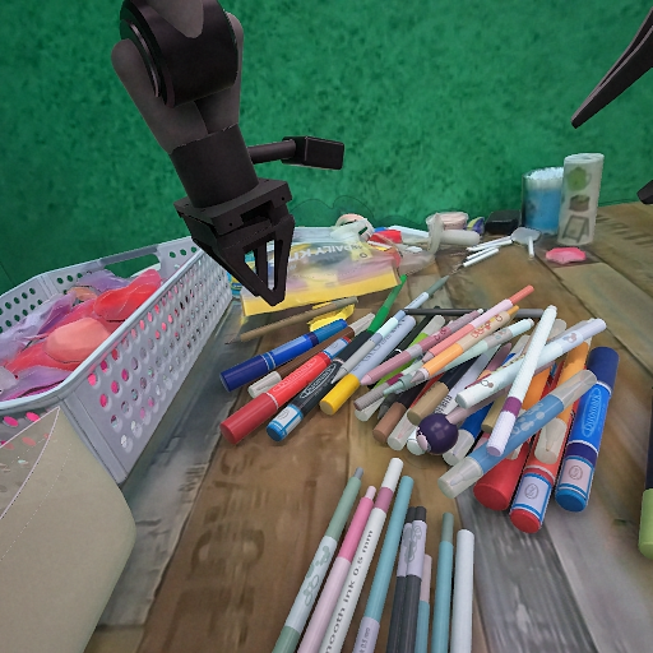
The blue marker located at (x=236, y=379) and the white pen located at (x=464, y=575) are 9.5 inches apart.
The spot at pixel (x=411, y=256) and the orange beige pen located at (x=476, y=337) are 10.1 inches apart.
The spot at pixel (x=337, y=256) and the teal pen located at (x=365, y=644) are 15.3 inches apart.
